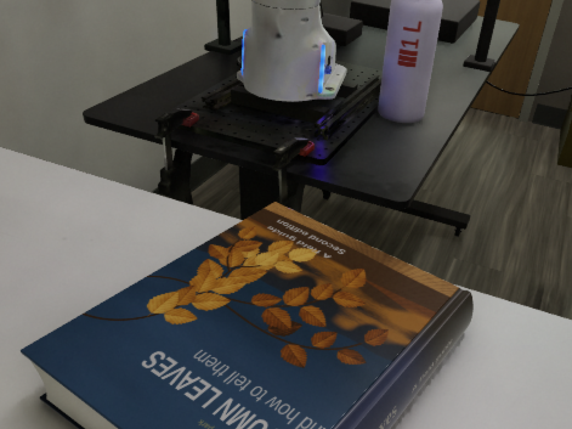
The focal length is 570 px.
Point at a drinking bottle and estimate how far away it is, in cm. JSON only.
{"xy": [413, 62], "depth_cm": 98.9}
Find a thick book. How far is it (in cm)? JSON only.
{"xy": [245, 326], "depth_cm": 37.4}
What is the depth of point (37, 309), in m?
0.43
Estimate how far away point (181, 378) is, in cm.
33.4
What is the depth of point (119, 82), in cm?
170.2
